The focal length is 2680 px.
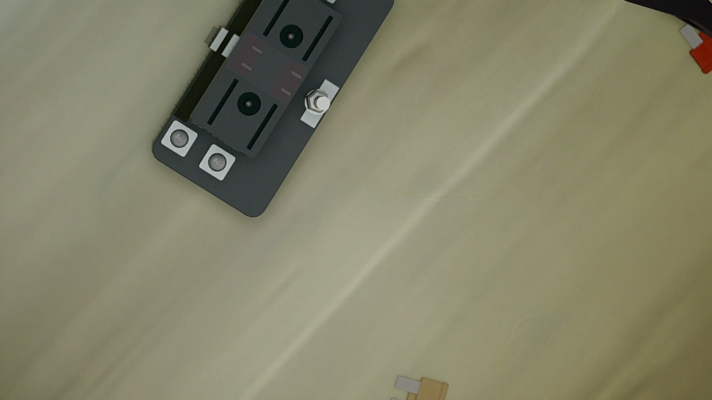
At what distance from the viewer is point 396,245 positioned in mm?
1005

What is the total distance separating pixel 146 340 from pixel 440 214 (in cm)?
12.0

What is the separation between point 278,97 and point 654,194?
15.3cm

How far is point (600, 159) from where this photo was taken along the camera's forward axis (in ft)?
3.332

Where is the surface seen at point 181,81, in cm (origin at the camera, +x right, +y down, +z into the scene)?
(-6.4, -4.4, 98.7)

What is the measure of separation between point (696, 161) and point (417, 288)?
0.118 m

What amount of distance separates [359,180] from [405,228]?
2.5 cm

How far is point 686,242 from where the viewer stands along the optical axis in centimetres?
102.3

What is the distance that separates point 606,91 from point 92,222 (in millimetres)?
200

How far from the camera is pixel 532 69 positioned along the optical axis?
39.71 inches

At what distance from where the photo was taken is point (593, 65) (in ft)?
3.321

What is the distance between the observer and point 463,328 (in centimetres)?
101.2

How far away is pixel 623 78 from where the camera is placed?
1.015 m

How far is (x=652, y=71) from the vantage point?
1.016m

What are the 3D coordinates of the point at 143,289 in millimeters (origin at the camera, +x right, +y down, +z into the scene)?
(-78, 33, 990)

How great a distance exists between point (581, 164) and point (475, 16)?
0.069 m

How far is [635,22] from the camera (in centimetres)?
101.4

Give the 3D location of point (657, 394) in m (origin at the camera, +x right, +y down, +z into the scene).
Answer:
(0.116, 0.075, 1.026)
